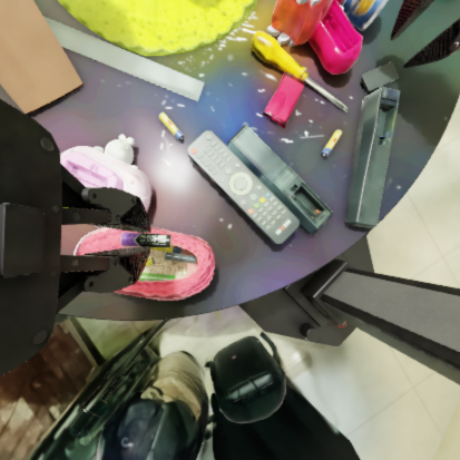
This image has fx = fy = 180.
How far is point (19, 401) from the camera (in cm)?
61.0
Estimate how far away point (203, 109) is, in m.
0.275
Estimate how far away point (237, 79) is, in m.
0.278
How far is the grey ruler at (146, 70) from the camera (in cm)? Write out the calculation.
Physical span ≈ 21.9 cm
Edge pixels: (52, 31), (200, 92)
Span in pixels = √((200 - 52)² + (92 - 31)²) = 160 px
Depth = focal length · physical span / span in pixels = 180 · 21.9 / 160 = 24.6 cm
